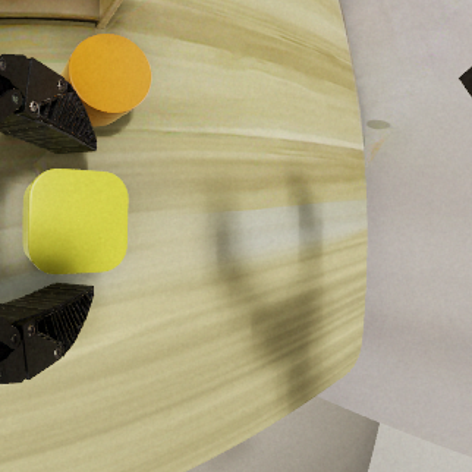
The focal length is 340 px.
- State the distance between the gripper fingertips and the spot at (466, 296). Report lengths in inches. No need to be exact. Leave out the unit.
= 17
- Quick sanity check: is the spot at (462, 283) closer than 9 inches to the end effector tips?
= No.
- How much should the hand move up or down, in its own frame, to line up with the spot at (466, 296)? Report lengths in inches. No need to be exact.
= down: 3
